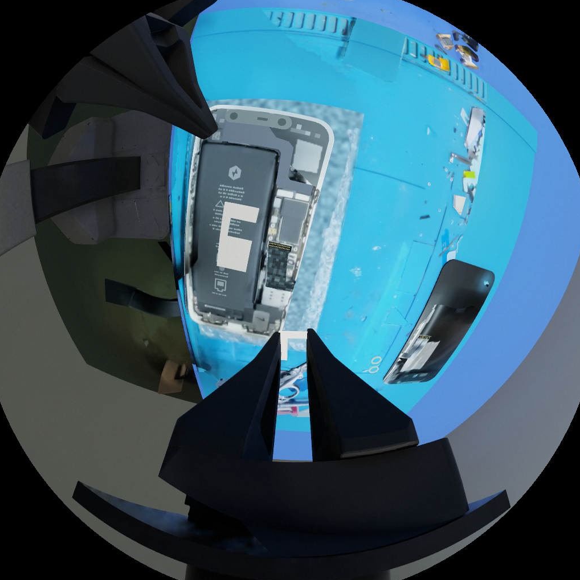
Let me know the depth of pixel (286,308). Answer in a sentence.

From the viewpoint of this photo, pixel (286,308) is 139 millimetres away.

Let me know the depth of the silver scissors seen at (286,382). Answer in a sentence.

From the viewpoint of this photo, the silver scissors seen at (286,382) is 190 millimetres away.

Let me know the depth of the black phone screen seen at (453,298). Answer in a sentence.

From the viewpoint of this photo, the black phone screen seen at (453,298) is 142 millimetres away.

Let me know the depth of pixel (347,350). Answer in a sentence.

From the viewpoint of this photo, pixel (347,350) is 174 millimetres away.

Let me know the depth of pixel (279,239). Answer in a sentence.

From the viewpoint of this photo, pixel (279,239) is 116 millimetres away.

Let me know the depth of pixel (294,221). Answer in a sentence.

From the viewpoint of this photo, pixel (294,221) is 111 millimetres away.

